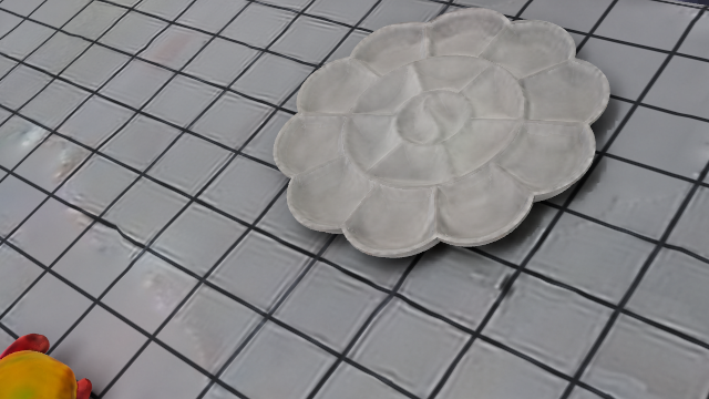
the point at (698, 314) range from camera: 34.6cm
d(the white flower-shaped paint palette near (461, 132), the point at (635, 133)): 8.5cm
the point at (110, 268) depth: 46.3cm
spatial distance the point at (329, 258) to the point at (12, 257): 19.9cm
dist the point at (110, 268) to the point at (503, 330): 22.1cm
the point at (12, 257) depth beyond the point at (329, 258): 7.0cm
